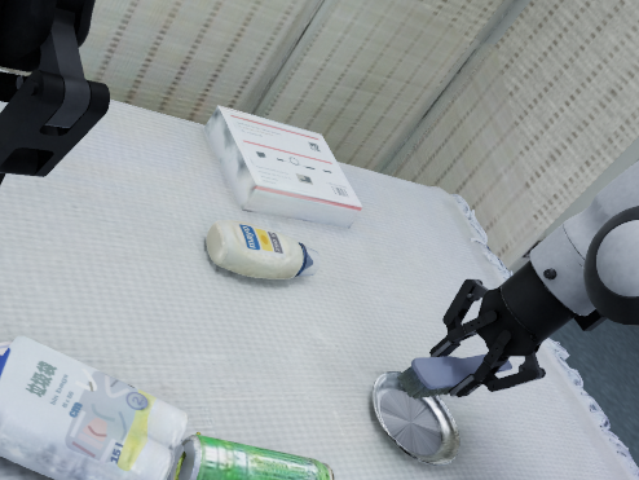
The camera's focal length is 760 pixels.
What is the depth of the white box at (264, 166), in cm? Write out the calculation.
Actual span ≈ 21.6 cm
Opposite edges: (216, 153), (354, 192)
Apparent span = √((354 - 216)² + (192 - 153)²) = 143 px
Depth = focal length × actual span / apparent span = 760 × 21.6 / 143 = 114.8 cm
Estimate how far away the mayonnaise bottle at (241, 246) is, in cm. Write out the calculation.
Actual span ≈ 12.4 cm
Opposite edges: (207, 235), (301, 267)
Apparent span = √((301 - 207)² + (267 - 235)²) = 99 px
Depth = focal length × actual span / apparent span = 760 × 12.4 / 99 = 95.2 cm
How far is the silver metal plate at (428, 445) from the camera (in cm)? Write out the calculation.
Actual span ≈ 13.5 cm
Opposite edges: (376, 379), (455, 457)
Apparent span = √((455 - 376)² + (457 - 379)²) = 111 px
Depth = focal length × actual span / apparent span = 760 × 13.5 / 111 = 92.4 cm
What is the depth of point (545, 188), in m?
1.515
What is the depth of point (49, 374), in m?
0.622
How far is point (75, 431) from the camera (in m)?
0.603
